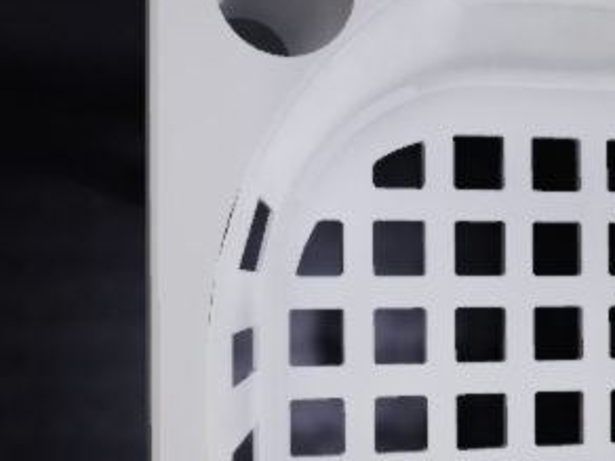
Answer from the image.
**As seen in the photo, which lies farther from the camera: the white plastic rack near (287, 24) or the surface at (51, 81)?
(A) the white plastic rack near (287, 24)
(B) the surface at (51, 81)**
B

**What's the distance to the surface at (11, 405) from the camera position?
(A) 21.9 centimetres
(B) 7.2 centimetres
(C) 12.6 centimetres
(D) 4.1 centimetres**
A

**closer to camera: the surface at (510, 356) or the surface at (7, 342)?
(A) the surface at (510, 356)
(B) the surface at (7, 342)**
A

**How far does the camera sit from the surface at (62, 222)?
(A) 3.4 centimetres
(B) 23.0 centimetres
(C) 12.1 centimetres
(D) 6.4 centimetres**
B

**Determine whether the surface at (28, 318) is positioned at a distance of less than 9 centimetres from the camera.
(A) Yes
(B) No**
B

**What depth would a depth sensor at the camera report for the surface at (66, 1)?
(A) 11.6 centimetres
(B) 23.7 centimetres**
B

